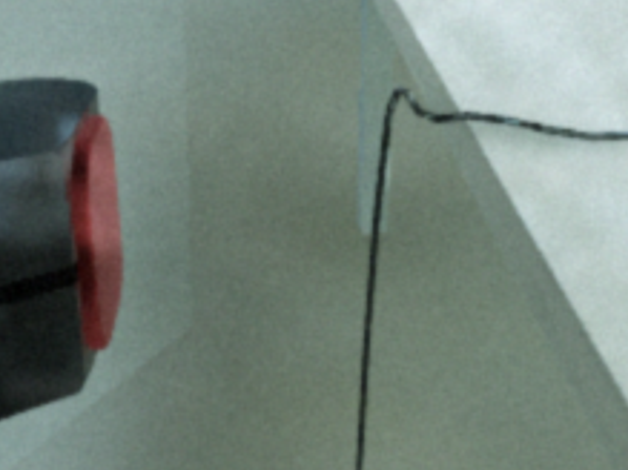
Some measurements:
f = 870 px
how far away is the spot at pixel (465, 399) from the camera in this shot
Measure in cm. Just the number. 128.8
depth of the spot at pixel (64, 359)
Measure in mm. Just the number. 129
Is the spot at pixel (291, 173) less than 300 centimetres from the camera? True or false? True.
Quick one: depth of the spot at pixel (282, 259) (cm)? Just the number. 157.5
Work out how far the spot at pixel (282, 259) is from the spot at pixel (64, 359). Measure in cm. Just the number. 144.6
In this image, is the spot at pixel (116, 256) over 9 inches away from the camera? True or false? False.
